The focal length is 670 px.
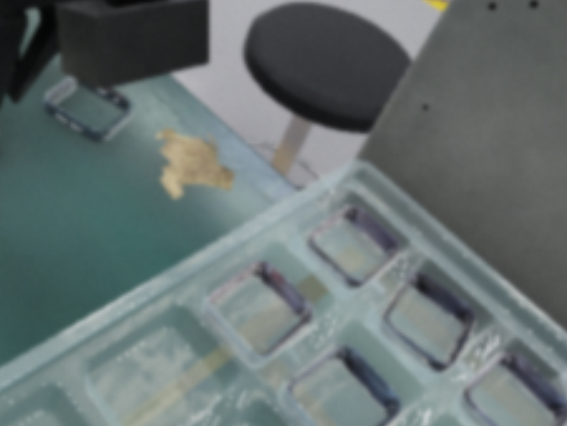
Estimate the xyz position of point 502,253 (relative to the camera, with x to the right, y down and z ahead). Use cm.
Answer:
(13.0, 2.1, 45.3)

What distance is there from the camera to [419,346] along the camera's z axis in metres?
0.375

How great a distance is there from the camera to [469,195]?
0.448 m

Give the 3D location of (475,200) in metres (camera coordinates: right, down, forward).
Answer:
(0.114, -0.011, 0.448)

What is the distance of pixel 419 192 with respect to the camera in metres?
0.471

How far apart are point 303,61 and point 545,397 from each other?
0.756 m

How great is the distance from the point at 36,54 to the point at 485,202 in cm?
29.1

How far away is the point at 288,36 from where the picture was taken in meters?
1.095

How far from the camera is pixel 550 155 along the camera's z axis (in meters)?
0.405

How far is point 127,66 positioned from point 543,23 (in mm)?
262

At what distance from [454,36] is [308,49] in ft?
2.318

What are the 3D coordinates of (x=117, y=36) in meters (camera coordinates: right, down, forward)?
(-0.049, -0.052, 0.186)

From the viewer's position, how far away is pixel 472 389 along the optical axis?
14.64 inches

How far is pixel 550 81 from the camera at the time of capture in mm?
386

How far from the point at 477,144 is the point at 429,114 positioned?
34 mm

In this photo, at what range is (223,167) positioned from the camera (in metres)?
0.421

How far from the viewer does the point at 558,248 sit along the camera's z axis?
1.407 feet
